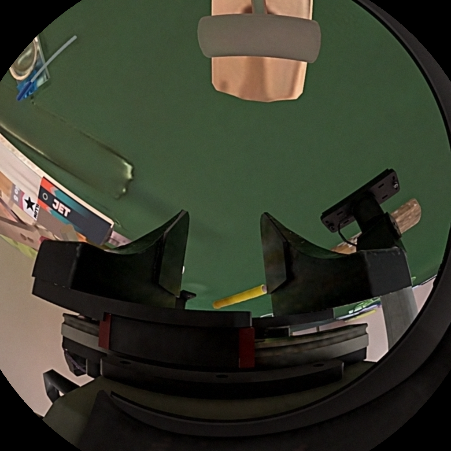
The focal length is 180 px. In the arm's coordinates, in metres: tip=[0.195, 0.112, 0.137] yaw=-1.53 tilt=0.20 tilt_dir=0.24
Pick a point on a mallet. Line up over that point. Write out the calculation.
Mallet: at (250, 33)
Spot straight below the gripper: (229, 133)
Offset right in the image ≈ 0.016 m
Offset up in the image ≈ 0.136 m
Image right, in the arm's axes = (cos(yaw), sin(yaw)) = (cos(-1.53), sin(-1.53)) = (0.041, -0.999)
Image up, in the arm's axes = (-sin(yaw), cos(yaw)) = (0.999, 0.041)
Move = offset right × image right + offset up × image up = 0.016 × (0.041, -0.999) + 0.136 × (0.999, 0.041) = (0.137, -0.010) m
Target = tip + move = (0.195, 0.112) + (0.137, -0.010) = (0.332, 0.102) m
Distance to move = √(0.137² + (-0.010)²) = 0.137 m
Already lined up (within 0.02 m)? 0.137 ≥ 0.02, so no
